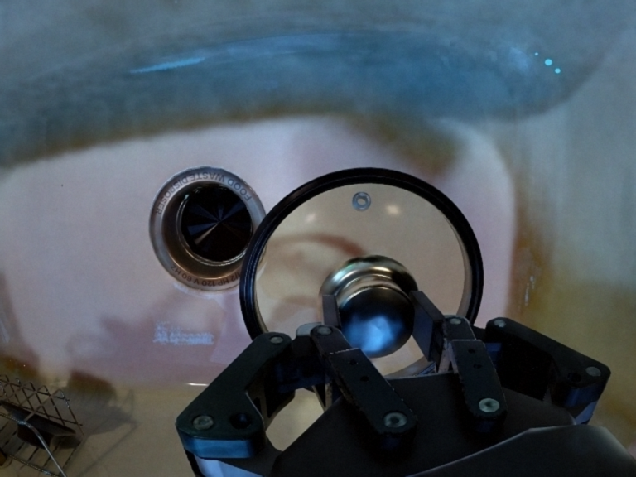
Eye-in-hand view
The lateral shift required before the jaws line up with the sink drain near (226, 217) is 11.9 cm to the left.
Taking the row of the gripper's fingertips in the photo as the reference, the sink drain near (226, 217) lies above it.
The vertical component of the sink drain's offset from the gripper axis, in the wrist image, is 2.6 cm up.
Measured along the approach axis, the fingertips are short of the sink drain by 17.3 cm.
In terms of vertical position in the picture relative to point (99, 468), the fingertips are further up.
